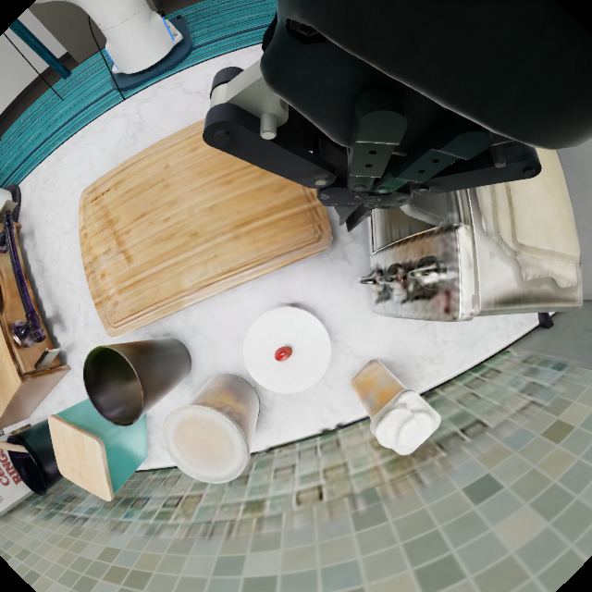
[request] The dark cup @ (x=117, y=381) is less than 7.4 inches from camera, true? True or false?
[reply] False.
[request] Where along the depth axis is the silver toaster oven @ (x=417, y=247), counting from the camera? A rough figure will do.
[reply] 9 inches.
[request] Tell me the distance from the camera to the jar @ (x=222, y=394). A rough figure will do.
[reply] 12 inches.
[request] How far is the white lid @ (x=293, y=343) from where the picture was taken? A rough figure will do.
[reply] 13 inches.
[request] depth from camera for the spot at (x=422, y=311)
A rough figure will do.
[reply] 9 inches.
